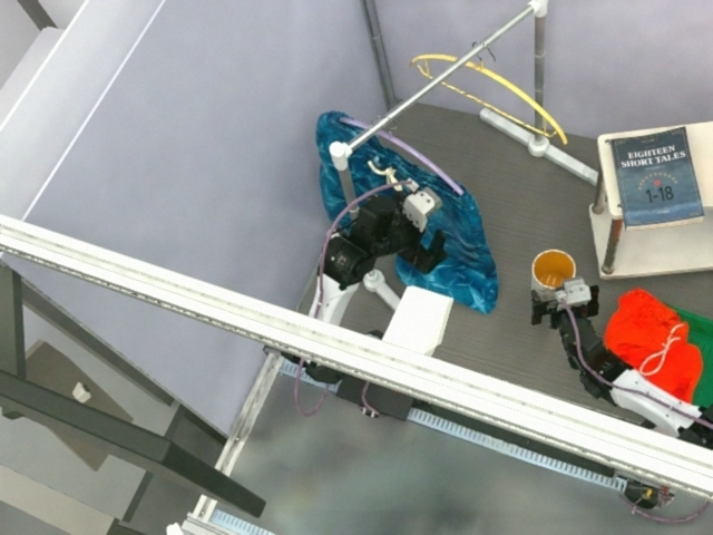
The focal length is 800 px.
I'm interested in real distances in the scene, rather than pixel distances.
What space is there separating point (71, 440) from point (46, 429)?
2.227 feet

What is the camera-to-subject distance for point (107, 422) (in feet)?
2.590

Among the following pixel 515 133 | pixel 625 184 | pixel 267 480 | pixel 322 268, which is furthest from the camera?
pixel 515 133

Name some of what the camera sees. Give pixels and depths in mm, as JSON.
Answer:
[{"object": "dark blue book", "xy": [658, 180], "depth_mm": 1610}, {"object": "clothes rack", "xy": [543, 147], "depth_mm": 2097}, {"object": "yellow hanger", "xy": [518, 91], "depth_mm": 1656}, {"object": "purple hanger", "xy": [447, 178], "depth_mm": 1636}]

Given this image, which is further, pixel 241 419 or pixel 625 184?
pixel 241 419

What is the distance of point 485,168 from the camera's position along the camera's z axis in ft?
7.001

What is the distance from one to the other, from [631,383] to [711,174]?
0.475 meters

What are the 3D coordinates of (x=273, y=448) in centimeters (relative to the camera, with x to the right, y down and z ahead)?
(-19.7, 42.9, 190.0)

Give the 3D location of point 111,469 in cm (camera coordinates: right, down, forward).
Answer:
(-59.6, 49.3, 195.2)

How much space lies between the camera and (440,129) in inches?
87.28

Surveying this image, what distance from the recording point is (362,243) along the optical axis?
1.445 metres

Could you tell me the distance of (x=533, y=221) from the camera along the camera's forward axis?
203.8 cm

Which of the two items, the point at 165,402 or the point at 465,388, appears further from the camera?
the point at 165,402

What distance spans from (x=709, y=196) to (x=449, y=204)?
0.517m

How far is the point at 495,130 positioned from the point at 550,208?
0.287 metres

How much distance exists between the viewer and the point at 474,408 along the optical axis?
84.1cm

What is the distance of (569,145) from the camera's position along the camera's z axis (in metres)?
2.116

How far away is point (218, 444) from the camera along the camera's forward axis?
2.350 metres
